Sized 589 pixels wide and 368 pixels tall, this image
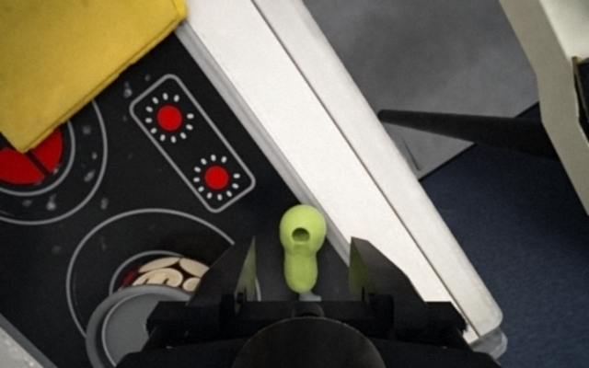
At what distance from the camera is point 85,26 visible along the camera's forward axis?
146 mm

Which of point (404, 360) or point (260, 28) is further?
point (260, 28)

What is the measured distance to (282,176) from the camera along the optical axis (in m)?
0.17

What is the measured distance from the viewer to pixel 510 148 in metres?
0.34

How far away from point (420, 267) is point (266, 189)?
96 millimetres

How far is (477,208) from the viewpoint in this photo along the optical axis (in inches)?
14.04

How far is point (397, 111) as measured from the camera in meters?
0.73

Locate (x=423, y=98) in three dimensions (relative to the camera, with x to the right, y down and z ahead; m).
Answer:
(0.349, -0.230, 0.872)

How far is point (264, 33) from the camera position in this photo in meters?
0.15

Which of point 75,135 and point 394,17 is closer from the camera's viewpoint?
point 75,135

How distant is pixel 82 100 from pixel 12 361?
0.563 ft

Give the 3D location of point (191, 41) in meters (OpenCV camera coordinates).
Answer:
(-0.048, -0.067, 0.152)

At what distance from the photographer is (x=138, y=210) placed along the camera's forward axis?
0.569ft

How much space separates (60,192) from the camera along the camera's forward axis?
0.17 meters

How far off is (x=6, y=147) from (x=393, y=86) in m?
0.85

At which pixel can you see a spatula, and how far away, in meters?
(297, 226), 0.151 meters

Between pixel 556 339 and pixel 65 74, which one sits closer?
pixel 65 74

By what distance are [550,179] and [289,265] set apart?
30.6cm
